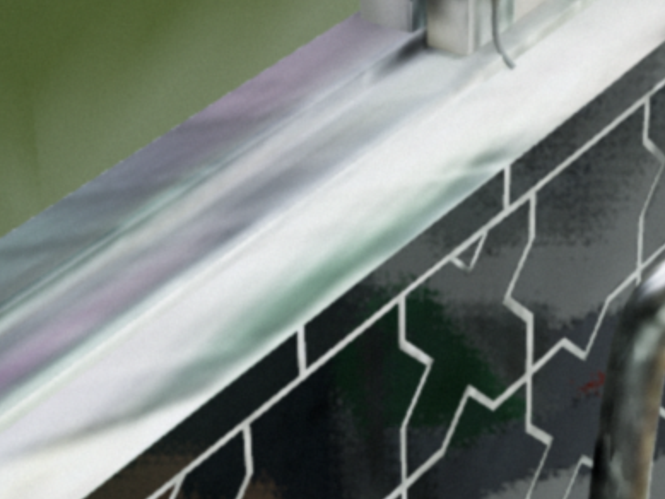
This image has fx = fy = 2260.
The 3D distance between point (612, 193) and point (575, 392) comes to 0.10 m.
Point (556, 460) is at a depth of 1.12 m.
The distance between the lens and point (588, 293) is 1.09 m.
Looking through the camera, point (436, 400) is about 0.99 m away.
